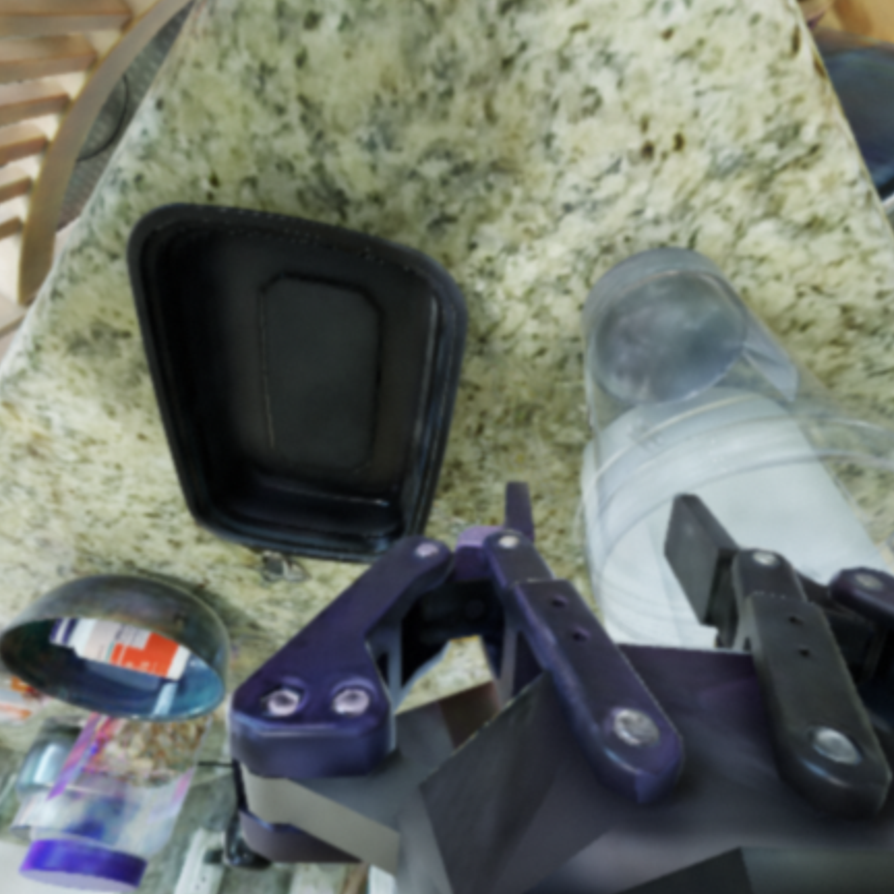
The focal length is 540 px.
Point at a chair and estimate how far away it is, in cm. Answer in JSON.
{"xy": [34, 141], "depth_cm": 44.8}
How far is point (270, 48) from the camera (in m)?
0.213
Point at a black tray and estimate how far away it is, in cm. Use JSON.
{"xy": [354, 352], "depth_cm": 30.1}
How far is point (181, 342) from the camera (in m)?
0.273
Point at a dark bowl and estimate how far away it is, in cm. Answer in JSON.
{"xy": [145, 607], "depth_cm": 42.4}
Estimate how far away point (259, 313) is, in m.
0.291
